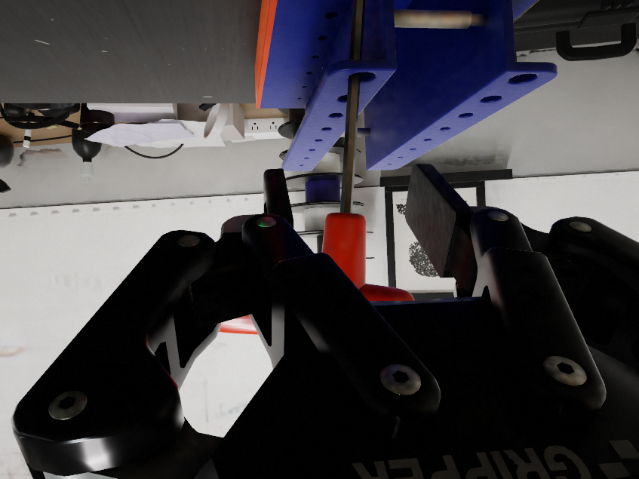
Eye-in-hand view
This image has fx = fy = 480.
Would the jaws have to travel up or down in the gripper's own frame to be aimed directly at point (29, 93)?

In gripper coordinates, the vertical direction toward point (29, 93) is down.

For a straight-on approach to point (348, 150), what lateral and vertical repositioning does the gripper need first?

To line the gripper up with point (348, 150), it should move 0.4 centimeters to the right and 0.8 centimeters up.

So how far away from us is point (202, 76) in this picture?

The depth at point (202, 76) is 37.4 centimeters.

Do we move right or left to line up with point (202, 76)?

From the hand's current position, point (202, 76) is to the left.

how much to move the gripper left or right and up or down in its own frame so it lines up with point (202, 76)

Aligning the claw with point (202, 76) in the end effector's frame takes 6.5 centimeters to the left and 1.4 centimeters down.

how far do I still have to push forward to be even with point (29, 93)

The axial distance from the jaws to point (29, 93) is 27.1 centimeters.

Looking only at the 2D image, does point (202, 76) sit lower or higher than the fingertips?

Point (202, 76) is higher in the 2D image.

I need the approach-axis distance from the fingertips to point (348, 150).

In the pointing direction, the distance still to close between the jaws and point (348, 150) is 1.6 centimeters.

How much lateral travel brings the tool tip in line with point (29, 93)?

To be in line with point (29, 93), the fingertips should slide 21.2 centimeters to the left.

